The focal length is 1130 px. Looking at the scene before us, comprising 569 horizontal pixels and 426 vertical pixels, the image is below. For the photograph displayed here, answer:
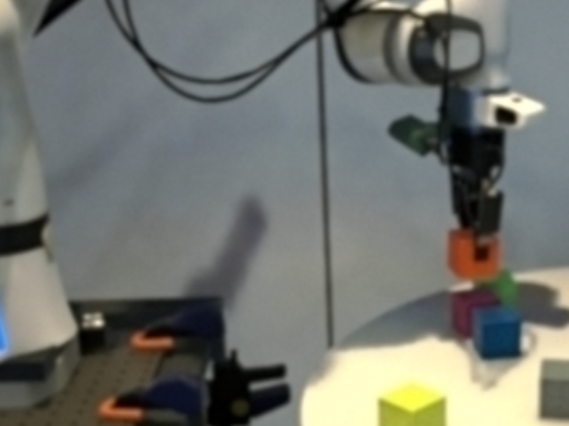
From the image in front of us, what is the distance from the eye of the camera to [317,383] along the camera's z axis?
1.378 m

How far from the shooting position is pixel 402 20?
1333mm

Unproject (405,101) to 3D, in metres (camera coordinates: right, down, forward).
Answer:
(0.228, -0.210, 2.140)

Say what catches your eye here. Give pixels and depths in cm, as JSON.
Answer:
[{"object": "gray cube", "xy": [558, 395], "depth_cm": 123.1}, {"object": "dark blue cube", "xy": [501, 336], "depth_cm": 140.5}]

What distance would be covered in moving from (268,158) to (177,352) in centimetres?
85.9

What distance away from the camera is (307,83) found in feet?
7.026

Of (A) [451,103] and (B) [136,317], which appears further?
(B) [136,317]

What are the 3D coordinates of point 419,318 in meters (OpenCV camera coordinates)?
(0.188, 0.147, 1.573)

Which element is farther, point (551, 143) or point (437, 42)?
point (551, 143)

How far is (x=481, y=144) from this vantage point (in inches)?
55.23

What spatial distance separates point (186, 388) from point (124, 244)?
3.674ft

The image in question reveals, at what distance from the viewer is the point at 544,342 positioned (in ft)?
4.805

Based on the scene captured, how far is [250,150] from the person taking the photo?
2182 mm

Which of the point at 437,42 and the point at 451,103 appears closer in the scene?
the point at 437,42

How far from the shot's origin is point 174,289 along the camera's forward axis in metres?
2.266

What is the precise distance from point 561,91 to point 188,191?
2.403 ft

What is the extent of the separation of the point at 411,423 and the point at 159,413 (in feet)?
0.876

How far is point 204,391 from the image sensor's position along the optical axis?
1.163 metres
